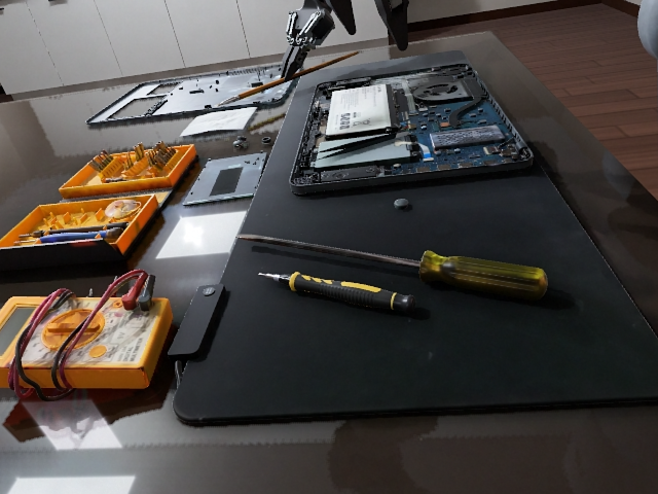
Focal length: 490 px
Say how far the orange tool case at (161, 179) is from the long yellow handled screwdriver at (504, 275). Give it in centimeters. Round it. 42
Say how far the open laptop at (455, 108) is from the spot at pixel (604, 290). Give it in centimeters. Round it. 36
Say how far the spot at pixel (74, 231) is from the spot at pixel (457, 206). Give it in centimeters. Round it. 39
